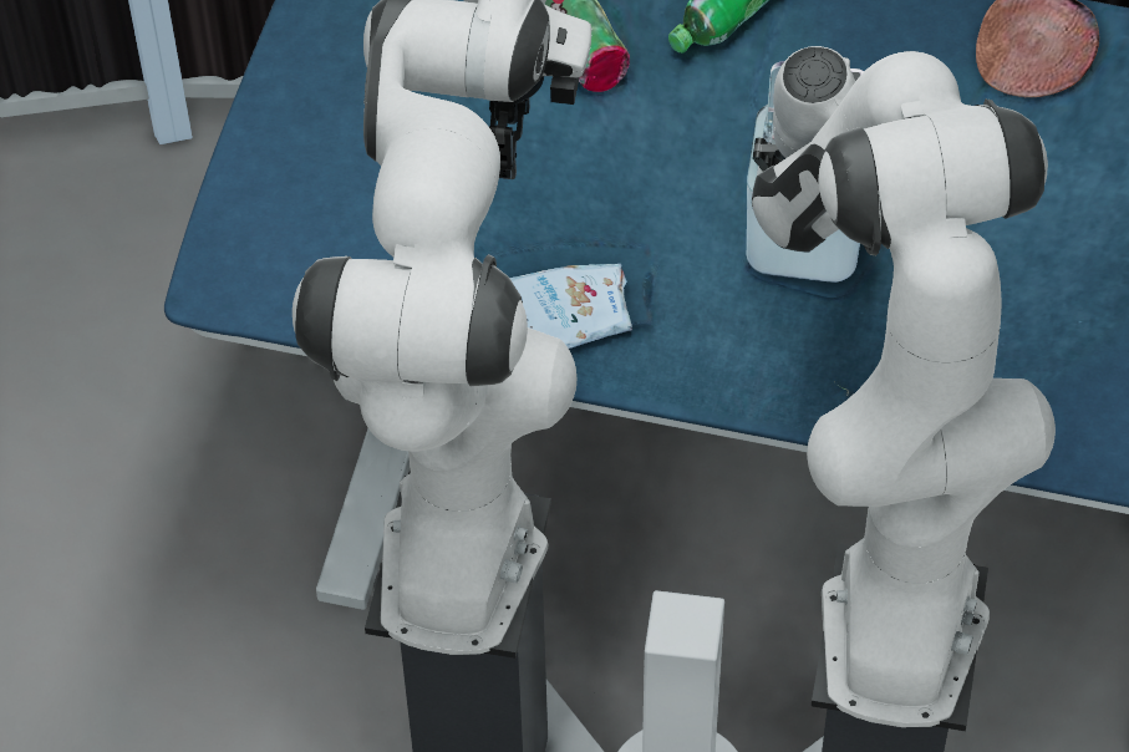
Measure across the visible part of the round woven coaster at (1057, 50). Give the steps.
Real span: about 15.3 cm
Edges: (977, 42), (1099, 42)
Apparent span = 1099 - 977 = 122 px
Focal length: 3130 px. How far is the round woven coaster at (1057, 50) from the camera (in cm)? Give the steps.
Distance = focal length * real span / apparent span = 3130 * 15.3 / 122 = 392.5 cm
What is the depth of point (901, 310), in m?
3.009
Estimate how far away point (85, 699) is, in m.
4.239
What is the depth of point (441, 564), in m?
3.416
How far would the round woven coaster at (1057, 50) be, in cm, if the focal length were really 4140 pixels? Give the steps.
Distance = focal length * real span / apparent span = 4140 * 15.3 / 122 = 519.2 cm
